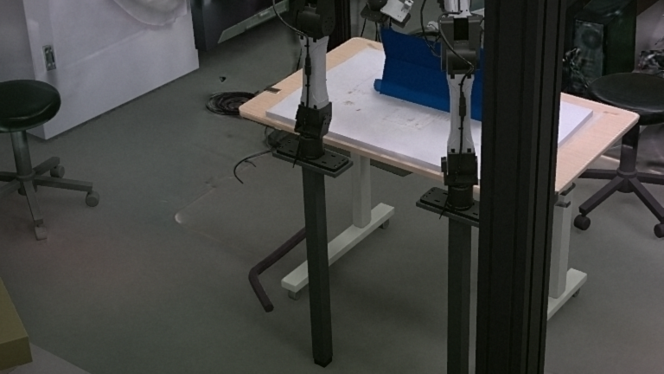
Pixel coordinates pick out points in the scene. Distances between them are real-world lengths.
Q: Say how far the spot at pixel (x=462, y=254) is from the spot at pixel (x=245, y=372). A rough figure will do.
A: 0.9 metres
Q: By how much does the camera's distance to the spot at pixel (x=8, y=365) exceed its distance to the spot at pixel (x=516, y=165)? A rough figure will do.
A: 2.0 metres
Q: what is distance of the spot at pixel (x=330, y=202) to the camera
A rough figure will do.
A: 4.5 metres
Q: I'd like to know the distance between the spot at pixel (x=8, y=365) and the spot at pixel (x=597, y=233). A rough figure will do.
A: 2.0 metres
